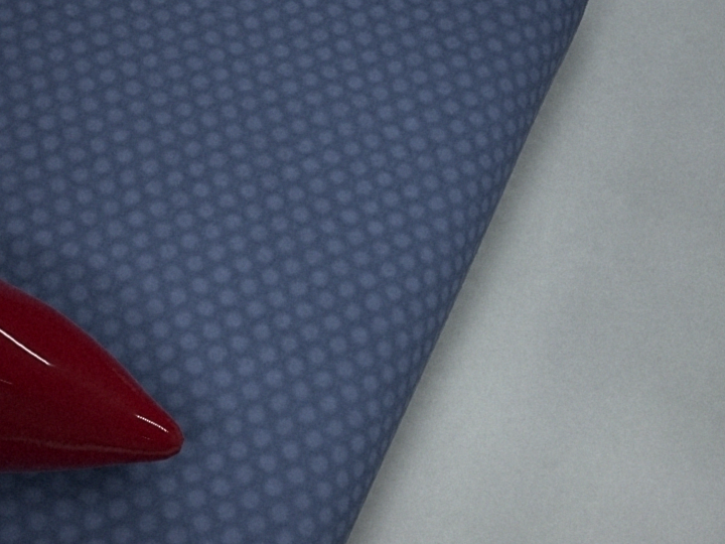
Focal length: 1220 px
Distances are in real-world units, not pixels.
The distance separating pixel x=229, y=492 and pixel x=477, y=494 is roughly 7 centimeters.
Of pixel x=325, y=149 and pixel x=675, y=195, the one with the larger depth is pixel x=675, y=195.
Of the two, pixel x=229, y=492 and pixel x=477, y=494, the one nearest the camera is pixel x=229, y=492.
